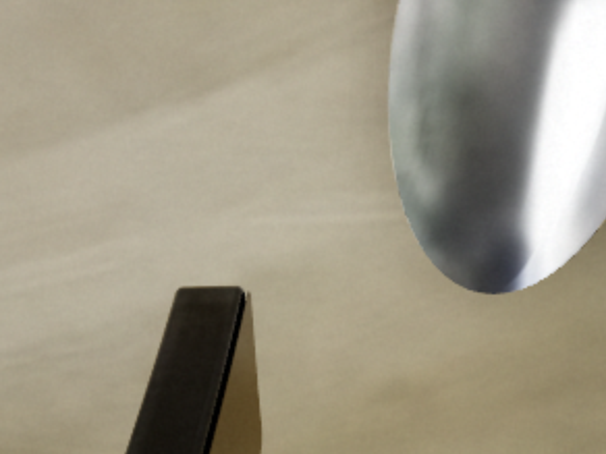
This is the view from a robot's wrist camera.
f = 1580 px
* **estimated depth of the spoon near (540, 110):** 0.22 m
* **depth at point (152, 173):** 0.25 m
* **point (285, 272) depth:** 0.26 m
